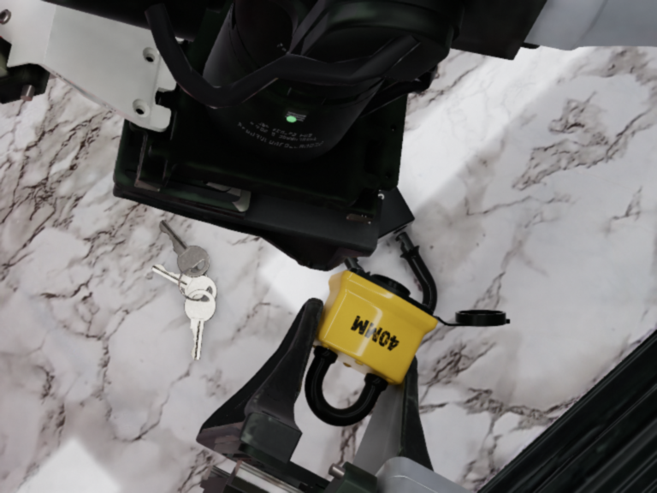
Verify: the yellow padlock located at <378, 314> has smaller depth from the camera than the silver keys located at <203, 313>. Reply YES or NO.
YES
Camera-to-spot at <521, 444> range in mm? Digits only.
813
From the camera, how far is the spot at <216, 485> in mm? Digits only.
590
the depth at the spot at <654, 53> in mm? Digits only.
863
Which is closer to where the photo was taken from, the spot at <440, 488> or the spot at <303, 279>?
spot at <440, 488>
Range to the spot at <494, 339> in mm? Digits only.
825
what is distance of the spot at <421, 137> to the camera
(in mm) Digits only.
849
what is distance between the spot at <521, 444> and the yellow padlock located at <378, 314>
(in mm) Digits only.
215
